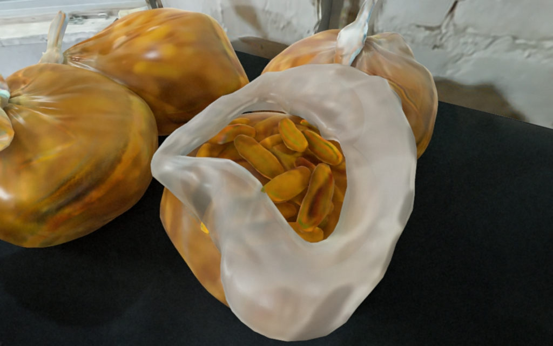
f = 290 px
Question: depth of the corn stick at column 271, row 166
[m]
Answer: 0.173

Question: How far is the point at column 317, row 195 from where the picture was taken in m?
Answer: 0.155

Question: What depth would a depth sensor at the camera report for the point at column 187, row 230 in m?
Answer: 0.187

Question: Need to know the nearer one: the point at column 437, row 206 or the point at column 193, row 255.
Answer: point at column 193, row 255

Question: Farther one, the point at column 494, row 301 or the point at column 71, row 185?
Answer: point at column 494, row 301

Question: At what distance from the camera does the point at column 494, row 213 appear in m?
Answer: 0.263

